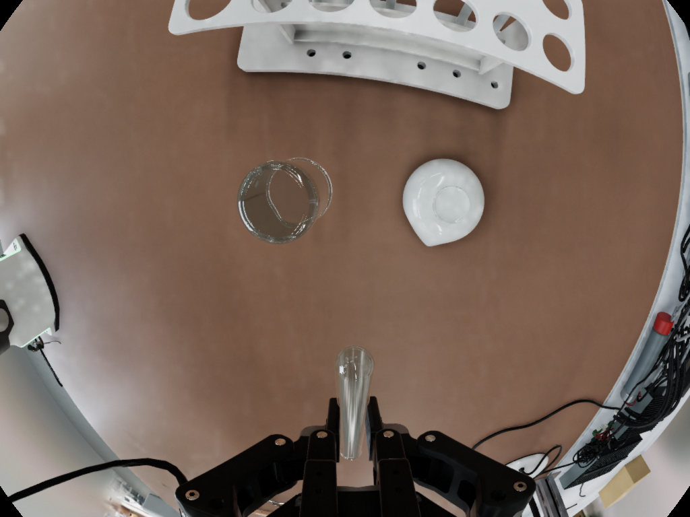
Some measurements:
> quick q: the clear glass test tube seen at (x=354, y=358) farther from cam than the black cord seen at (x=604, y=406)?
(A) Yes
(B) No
B
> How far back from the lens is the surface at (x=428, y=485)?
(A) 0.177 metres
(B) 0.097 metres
B
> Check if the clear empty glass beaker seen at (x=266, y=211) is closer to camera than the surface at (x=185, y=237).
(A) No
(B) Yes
B
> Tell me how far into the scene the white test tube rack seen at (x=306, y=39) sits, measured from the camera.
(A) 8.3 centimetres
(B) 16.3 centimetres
B
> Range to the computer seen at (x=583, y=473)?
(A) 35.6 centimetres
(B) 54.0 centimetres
A
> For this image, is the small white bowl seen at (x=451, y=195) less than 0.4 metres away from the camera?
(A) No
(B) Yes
B
